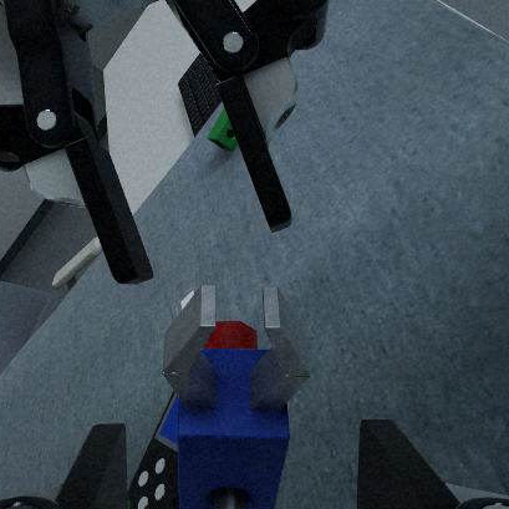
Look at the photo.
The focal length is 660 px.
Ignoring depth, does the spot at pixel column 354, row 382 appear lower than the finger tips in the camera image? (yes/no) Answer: No
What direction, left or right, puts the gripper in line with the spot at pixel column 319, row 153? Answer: right
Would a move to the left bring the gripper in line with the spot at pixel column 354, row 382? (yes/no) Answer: No
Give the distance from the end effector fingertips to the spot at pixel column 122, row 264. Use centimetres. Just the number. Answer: 6.2
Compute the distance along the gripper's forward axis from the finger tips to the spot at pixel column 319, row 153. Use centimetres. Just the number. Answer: 38.6
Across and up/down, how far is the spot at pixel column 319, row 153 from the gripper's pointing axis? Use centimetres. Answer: right by 7.6, up by 8.2
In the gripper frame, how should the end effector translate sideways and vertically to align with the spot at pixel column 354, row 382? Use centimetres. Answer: right by 7.2, down by 4.9
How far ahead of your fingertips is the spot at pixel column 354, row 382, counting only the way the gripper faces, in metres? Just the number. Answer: 0.225
